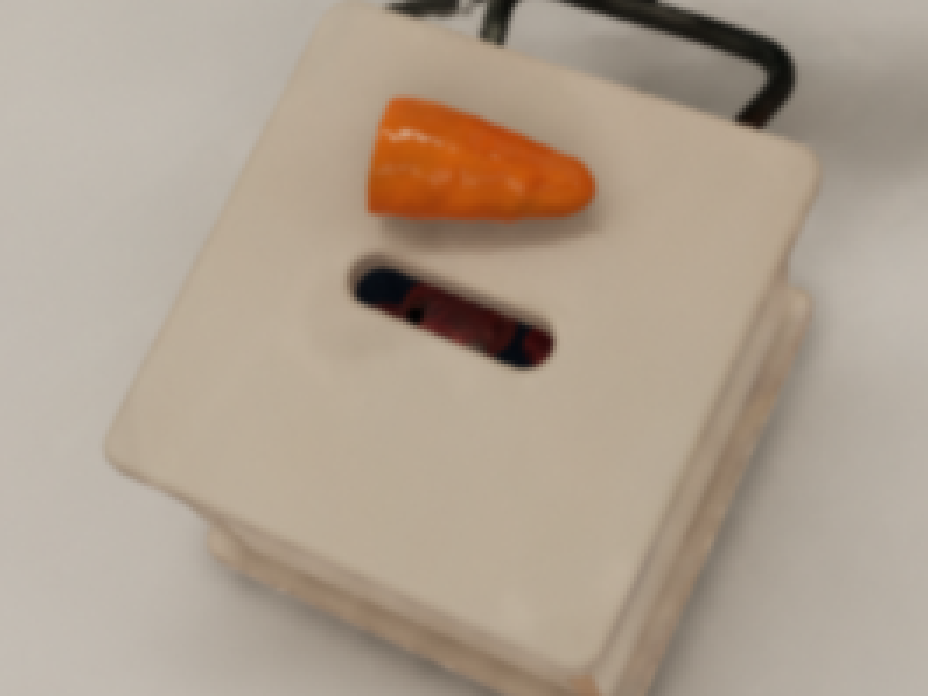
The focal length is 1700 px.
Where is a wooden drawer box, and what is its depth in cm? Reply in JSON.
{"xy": [474, 505], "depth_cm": 44.3}
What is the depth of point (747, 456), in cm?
52.8
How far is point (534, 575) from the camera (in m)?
0.434
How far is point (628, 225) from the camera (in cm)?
45.3
